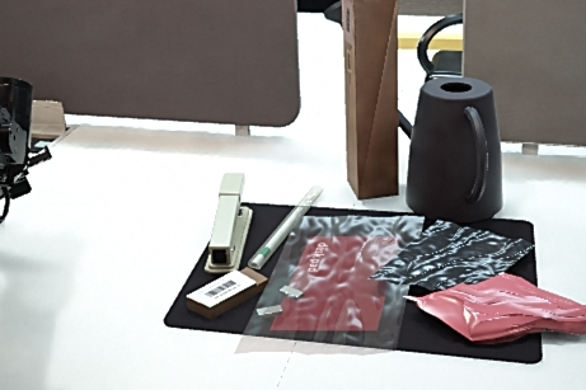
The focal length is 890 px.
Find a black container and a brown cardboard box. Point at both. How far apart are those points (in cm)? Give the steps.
Black container: pixel (465, 163), depth: about 111.2 cm
Brown cardboard box: pixel (378, 3), depth: about 112.6 cm
Gap in the image plane: about 22.8 cm
Depth gap = 112.6 - 111.2 = 1.4 cm
Distance = sqrt(gap in the image plane^2 + depth gap^2) = sqrt(22.8^2 + 1.4^2) = 22.8 cm
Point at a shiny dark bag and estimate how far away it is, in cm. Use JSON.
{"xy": [448, 252], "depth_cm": 104.8}
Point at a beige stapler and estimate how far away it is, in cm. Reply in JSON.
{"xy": [229, 257], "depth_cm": 106.1}
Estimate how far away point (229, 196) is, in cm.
112.9
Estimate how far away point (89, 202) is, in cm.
126.2
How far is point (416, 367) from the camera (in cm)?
88.5
